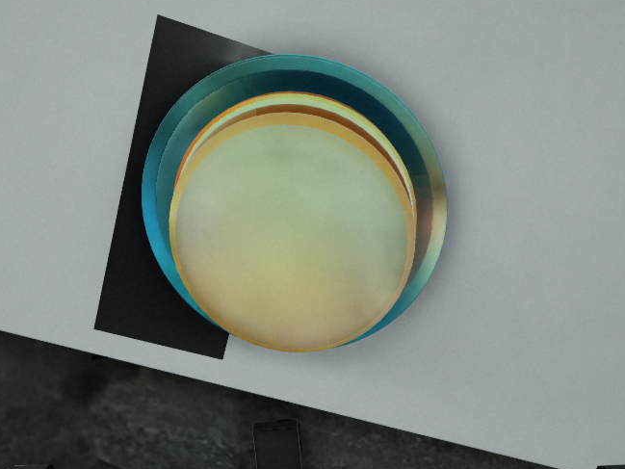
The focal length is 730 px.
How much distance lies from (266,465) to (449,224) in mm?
859

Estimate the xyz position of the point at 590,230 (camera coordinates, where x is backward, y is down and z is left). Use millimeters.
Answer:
(-251, -1, -95)

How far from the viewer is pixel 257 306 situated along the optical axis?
18.4cm

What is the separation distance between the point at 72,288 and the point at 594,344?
185mm

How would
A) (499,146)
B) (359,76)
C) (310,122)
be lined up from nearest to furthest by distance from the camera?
(310,122)
(359,76)
(499,146)

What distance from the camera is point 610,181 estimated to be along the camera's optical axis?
0.25 m

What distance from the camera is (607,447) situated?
0.878ft

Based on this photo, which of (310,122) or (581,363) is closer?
(310,122)

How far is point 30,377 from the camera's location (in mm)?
1099

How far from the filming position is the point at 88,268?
0.25 m

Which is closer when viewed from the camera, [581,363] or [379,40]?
[379,40]

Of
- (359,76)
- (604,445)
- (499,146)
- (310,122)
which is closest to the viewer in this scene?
(310,122)

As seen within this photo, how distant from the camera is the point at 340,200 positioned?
179 mm

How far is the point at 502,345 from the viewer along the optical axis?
0.26 meters

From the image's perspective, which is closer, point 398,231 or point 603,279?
point 398,231

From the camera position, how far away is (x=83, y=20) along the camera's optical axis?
0.24m

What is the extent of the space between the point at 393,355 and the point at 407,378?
0.034 feet

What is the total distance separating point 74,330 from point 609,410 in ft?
0.64

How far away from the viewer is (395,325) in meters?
0.26

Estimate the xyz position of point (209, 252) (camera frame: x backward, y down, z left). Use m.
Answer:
(-0.182, 0.005, 0.026)

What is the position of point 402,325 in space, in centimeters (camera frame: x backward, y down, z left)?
(-25.7, 3.2, -3.2)

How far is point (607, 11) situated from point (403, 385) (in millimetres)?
141
